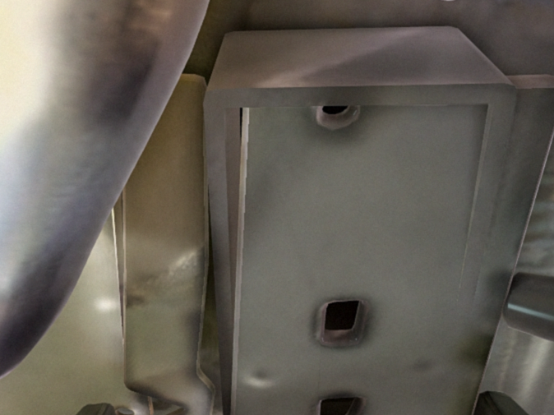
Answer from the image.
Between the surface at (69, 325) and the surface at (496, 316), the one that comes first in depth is the surface at (496, 316).
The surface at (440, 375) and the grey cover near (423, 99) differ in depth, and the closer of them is the grey cover near (423, 99).
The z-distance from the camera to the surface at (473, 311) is 7.1 centimeters.
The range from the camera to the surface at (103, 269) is 9.2 centimeters.
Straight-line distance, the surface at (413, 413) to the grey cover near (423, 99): 5.0 centimeters.
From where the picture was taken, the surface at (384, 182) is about 6.1 centimeters away.
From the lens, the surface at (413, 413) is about 8.1 centimeters away.
